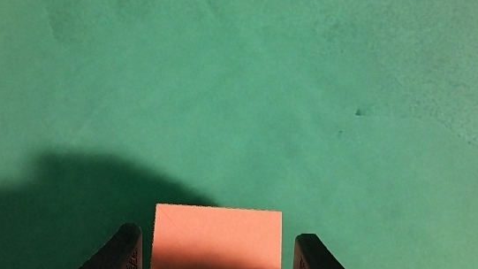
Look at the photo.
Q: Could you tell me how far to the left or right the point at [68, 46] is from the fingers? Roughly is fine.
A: 7 cm to the left.
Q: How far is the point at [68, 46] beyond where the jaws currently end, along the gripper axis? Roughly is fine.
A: Around 7 cm.
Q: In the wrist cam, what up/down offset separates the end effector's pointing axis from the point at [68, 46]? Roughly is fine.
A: 5 cm up.
